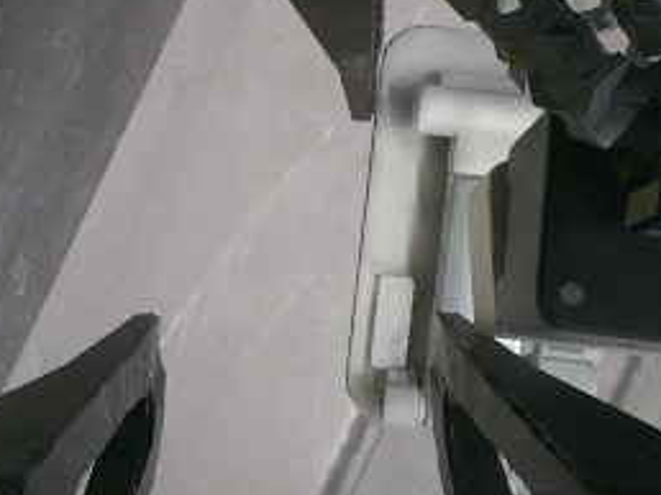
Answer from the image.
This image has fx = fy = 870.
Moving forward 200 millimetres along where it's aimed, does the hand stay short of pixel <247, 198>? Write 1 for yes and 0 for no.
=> 1
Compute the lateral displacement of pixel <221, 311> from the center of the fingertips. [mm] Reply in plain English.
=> To line the gripper up with pixel <221, 311>, it needs to move 46 millimetres left.
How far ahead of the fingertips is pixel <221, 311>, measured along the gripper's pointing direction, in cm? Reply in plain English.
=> The axial distance from the jaws to pixel <221, 311> is 34 centimetres.
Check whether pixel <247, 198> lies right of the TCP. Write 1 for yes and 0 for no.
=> 0
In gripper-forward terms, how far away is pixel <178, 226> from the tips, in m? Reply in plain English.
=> Looking down the gripper's axis, the fingertips are behind pixel <178, 226> by 0.37 metres.
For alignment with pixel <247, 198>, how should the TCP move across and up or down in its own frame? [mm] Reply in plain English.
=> Aligning the claw with pixel <247, 198> in the tool frame takes 29 millimetres left and 161 millimetres down.
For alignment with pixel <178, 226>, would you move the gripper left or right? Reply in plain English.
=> Aligning the TCP with pixel <178, 226> requires a shift to the left.
